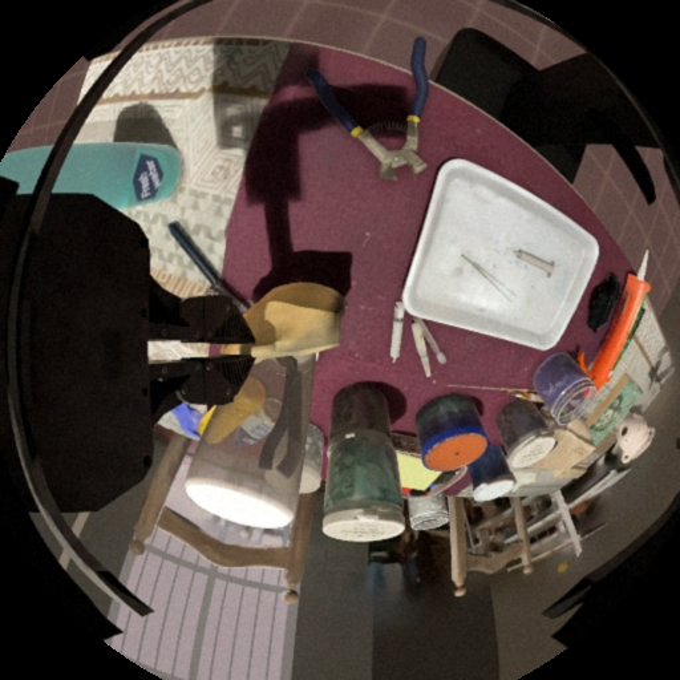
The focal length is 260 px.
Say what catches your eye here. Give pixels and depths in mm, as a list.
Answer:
- wooden chair [278,558]: 493 mm
- white tray [472,229]: 290 mm
- yellow cloth [311,330]: 211 mm

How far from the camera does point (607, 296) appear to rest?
0.291 m

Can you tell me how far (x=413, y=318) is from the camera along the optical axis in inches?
14.12

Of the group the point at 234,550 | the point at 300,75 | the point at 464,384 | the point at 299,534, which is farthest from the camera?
the point at 299,534

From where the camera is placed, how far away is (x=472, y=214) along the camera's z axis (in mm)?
280

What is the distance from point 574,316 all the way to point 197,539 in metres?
0.950

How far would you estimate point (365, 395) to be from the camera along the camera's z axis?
414 mm

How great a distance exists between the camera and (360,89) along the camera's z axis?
0.208m

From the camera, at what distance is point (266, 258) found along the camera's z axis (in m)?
0.331

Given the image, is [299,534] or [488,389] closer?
[488,389]

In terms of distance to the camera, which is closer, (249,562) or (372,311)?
(372,311)

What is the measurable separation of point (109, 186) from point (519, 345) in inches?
23.68

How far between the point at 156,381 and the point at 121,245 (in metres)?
0.063

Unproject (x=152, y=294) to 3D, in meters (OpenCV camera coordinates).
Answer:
(-0.080, -0.020, 0.092)

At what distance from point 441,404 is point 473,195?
1.101 ft

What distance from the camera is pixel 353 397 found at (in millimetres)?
410

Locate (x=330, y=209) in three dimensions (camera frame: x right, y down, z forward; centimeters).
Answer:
(-1.2, -15.9, 29.4)

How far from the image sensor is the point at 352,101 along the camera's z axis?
0.715ft
